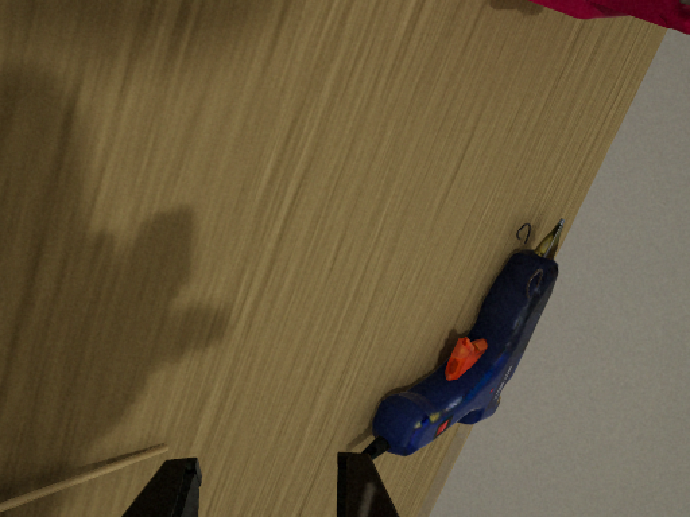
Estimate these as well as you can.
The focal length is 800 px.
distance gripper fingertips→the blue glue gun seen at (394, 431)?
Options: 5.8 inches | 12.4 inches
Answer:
12.4 inches
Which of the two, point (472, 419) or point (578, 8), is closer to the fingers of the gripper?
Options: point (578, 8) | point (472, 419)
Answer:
point (578, 8)
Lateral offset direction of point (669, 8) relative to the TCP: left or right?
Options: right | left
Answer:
right
